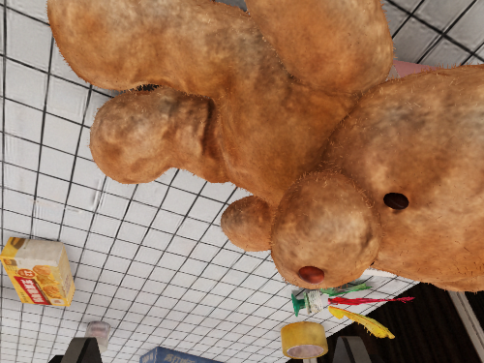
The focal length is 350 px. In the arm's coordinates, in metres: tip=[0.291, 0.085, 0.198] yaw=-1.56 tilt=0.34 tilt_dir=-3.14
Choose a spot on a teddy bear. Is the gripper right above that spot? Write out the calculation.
Teddy bear: pixel (328, 127)
Going straight down, the gripper lands at: (222, 85)
Gap right in the picture ≈ 0.064 m
Gap up in the picture ≈ 0.007 m (as if seen from straight overhead; perspective puts the point's pixel below the landing spot)
Picture right, in the arm's axes = (cos(yaw), sin(yaw)) = (cos(-1.56), sin(-1.56)) = (0.011, -1.000)
Picture up, in the arm's axes = (-sin(yaw), cos(yaw)) = (1.000, 0.011)
Move = gap right × picture right + gap up × picture up = 0.064 × (0.011, -1.000) + 0.007 × (1.000, 0.011) = (0.008, -0.064) m
Goal = tip + move = (0.291, 0.085) + (0.008, -0.064) = (0.299, 0.021) m
Distance to move = √(0.008² + (-0.064)²) = 0.064 m
Lined up (within 0.02 m)? 0.064 ≥ 0.02, so no
